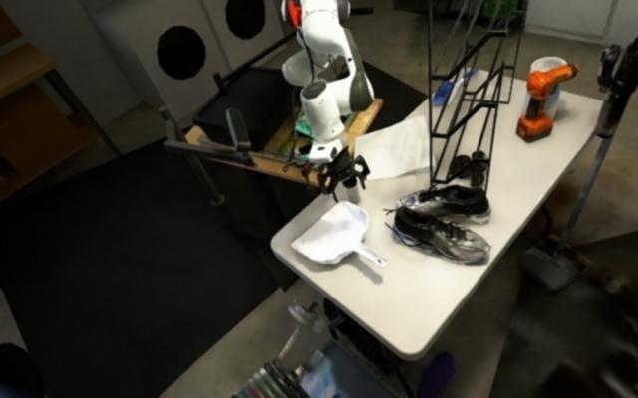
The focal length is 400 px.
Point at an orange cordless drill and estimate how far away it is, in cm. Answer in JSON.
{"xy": [542, 128], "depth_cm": 137.6}
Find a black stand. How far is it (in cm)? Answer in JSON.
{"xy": [490, 104], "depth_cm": 103.4}
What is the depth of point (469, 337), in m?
1.853
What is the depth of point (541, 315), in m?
1.837
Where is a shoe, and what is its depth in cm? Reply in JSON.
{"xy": [469, 247], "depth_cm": 112.9}
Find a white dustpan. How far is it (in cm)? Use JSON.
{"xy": [347, 226], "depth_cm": 133.6}
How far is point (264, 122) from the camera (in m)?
1.782
